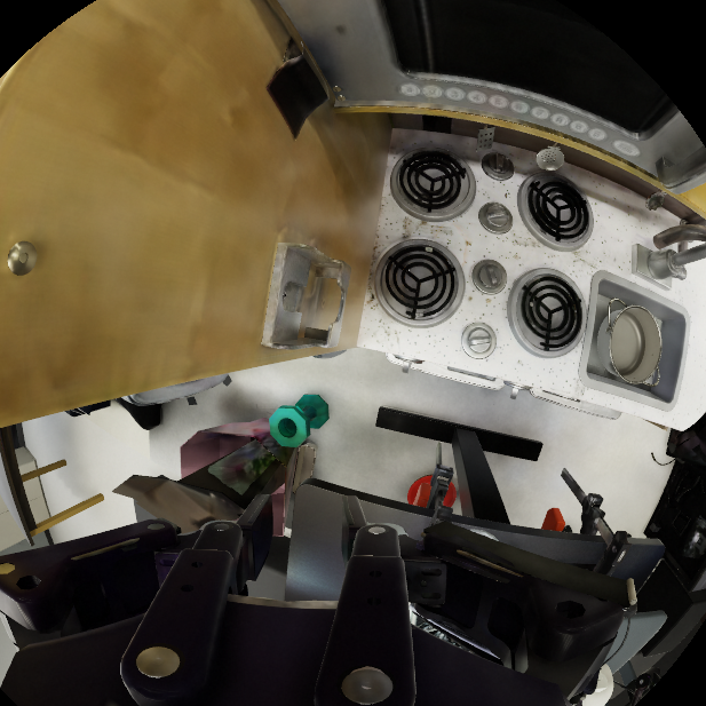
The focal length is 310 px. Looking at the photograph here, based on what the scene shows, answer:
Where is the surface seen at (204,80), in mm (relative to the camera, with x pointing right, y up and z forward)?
(-60, 123, 87)

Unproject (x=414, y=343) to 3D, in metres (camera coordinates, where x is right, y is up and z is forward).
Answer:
(0.091, 0.014, 0.451)

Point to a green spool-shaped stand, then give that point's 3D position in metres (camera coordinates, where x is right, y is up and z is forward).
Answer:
(290, 426), at (-0.203, -0.237, 0.962)

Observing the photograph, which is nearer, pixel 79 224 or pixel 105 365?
pixel 79 224

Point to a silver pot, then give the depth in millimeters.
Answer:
(640, 336), 403 millimeters

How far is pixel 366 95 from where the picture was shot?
19.1 cm

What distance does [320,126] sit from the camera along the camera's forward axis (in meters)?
0.20

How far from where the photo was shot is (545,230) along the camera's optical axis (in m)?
0.38

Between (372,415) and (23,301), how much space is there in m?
1.05

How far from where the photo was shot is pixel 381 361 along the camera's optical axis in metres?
1.04

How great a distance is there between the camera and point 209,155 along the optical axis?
4.32 inches

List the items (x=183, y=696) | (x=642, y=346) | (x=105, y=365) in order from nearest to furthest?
(x=183, y=696) → (x=105, y=365) → (x=642, y=346)

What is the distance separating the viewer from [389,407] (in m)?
1.04

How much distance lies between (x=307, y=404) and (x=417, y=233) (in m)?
0.79

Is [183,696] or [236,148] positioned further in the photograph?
[236,148]

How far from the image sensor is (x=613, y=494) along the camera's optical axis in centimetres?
83.2

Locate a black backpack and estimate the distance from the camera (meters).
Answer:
[667,453], 0.744 meters

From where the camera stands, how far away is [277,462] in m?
0.90

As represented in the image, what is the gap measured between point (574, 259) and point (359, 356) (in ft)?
2.51

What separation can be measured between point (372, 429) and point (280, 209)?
0.96m
